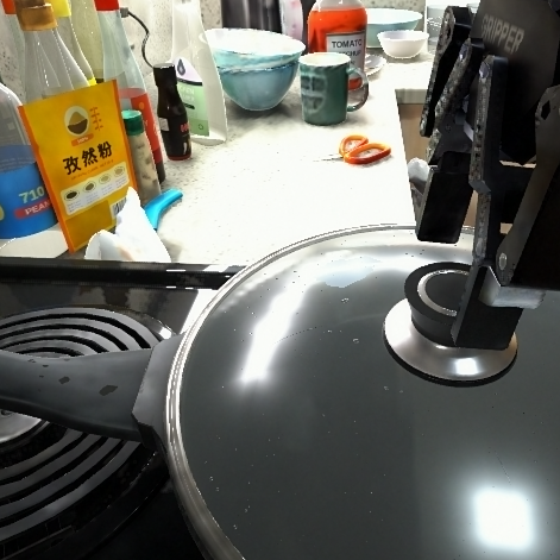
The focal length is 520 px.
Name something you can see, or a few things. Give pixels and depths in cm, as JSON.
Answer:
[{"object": "green mug", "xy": [322, 111], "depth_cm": 89.1}, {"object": "yellow spice packet", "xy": [81, 182], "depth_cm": 58.4}, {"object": "clear glass bottle", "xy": [45, 63], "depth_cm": 55.6}, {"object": "bowl", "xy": [259, 45], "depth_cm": 103.7}]

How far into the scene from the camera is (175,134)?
0.780 meters

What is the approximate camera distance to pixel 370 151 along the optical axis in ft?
2.640

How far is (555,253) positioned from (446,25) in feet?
0.439

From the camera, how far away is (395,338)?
234mm

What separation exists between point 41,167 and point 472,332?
0.495 m

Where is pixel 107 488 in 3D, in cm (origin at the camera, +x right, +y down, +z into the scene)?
(-10.5, 12.7, 33.3)

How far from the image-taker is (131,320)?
0.396 m

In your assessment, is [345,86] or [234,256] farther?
[345,86]

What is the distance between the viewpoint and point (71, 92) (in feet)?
1.791

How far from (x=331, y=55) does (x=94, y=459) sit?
816 millimetres

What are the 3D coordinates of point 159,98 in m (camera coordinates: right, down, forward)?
(-0.174, -0.266, 0.759)

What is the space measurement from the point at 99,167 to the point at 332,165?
33.2 centimetres

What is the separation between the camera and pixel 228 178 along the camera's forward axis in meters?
0.748

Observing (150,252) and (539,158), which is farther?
(150,252)

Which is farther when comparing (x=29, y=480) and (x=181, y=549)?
(x=29, y=480)

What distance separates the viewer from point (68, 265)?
0.466 meters

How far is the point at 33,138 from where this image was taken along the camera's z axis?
0.528m
